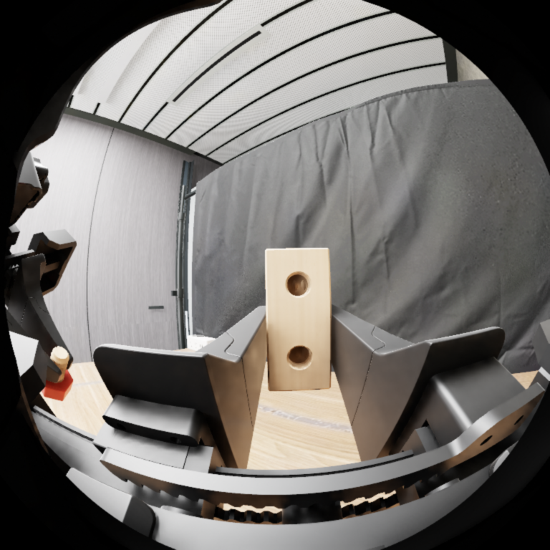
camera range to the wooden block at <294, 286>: 10.0 cm
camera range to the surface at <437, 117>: 43.2 cm
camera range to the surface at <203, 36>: 77.8 cm
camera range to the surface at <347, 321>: 8.4 cm
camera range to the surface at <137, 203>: 163.0 cm
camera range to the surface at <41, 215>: 98.8 cm
